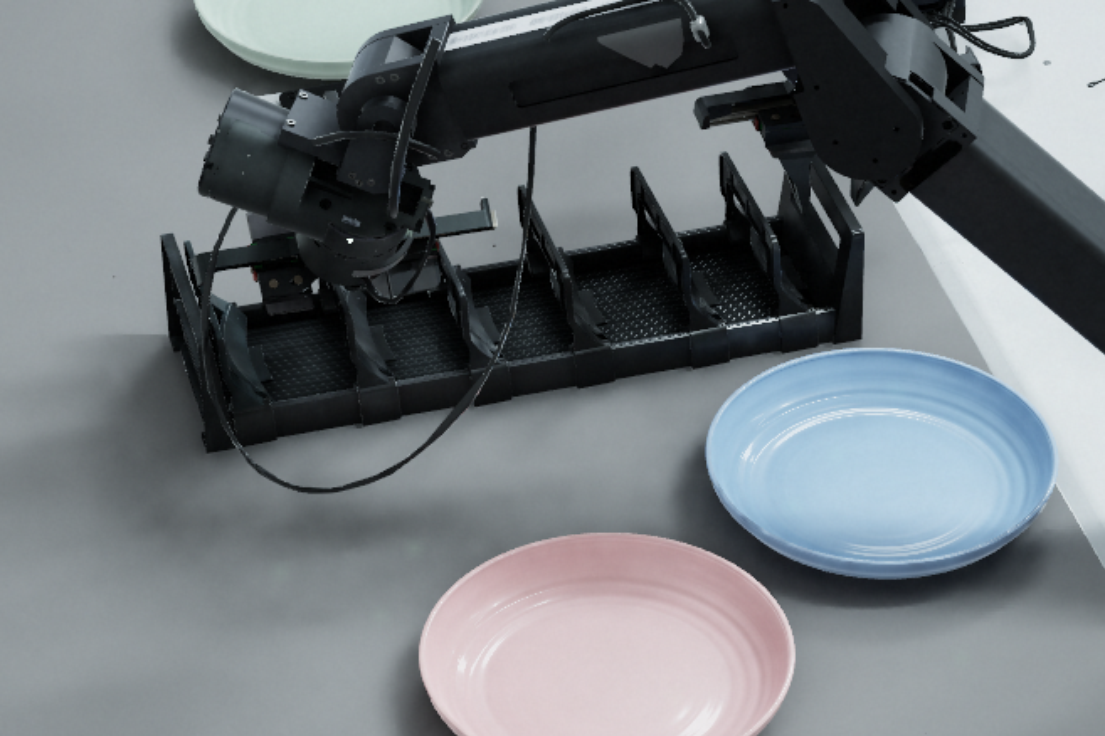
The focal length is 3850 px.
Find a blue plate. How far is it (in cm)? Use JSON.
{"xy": [872, 484], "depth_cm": 218.0}
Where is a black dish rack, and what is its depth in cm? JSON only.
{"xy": [599, 340], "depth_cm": 226.3}
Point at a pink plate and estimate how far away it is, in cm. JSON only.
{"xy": [641, 693], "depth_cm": 204.7}
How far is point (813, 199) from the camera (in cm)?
241.8
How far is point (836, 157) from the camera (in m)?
1.957
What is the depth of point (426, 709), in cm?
205.0
